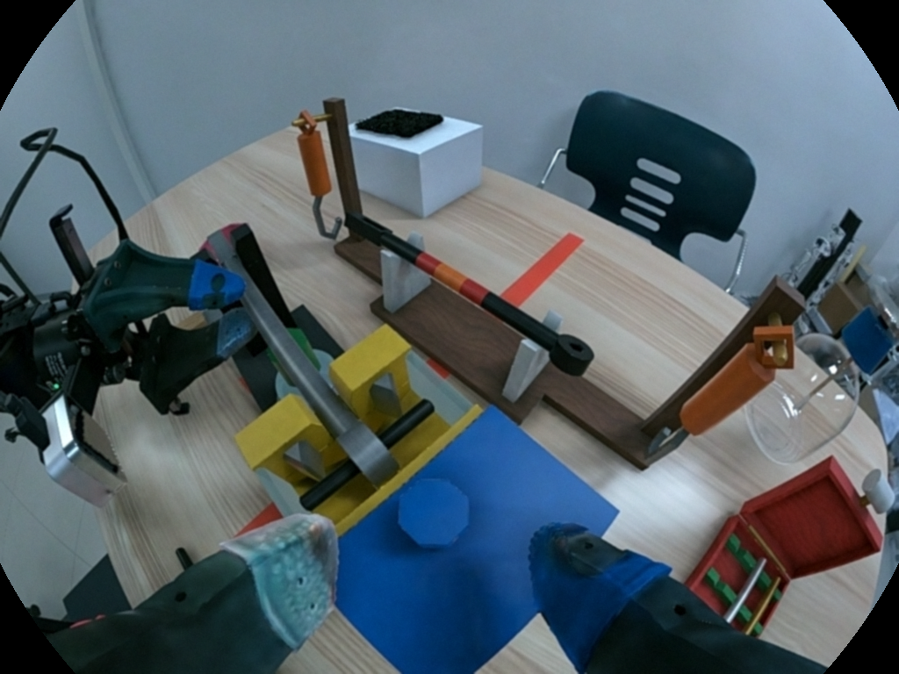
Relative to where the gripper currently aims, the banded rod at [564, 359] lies 64 mm right and 5 mm up.
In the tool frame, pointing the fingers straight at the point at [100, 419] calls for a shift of 335 mm left and 68 mm down.
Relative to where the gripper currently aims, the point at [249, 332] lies 105 mm left and 21 mm up.
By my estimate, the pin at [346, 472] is 115 mm from the camera.
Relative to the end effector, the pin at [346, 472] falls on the left.
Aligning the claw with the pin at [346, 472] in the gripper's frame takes 34 mm left and 16 mm down.
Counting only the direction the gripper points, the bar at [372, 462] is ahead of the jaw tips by 37 mm.
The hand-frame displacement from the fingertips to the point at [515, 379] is 43 mm right, 16 mm down and 134 mm forward.
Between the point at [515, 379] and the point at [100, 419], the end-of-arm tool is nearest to the point at [515, 379].
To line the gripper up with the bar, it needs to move 23 mm left.
